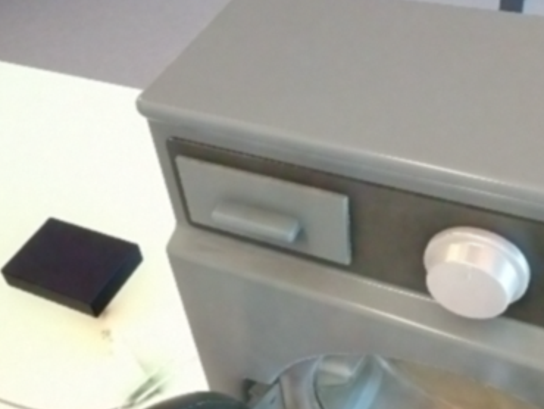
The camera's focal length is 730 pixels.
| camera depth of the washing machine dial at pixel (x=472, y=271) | 34 centimetres |
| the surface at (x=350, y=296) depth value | 41 centimetres |
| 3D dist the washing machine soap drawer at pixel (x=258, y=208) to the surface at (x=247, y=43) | 10 centimetres |
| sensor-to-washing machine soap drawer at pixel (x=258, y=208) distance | 40 centimetres |
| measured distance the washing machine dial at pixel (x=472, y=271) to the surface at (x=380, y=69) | 12 centimetres |
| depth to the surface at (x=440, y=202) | 34 centimetres |
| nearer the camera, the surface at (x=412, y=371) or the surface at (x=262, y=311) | the surface at (x=262, y=311) |
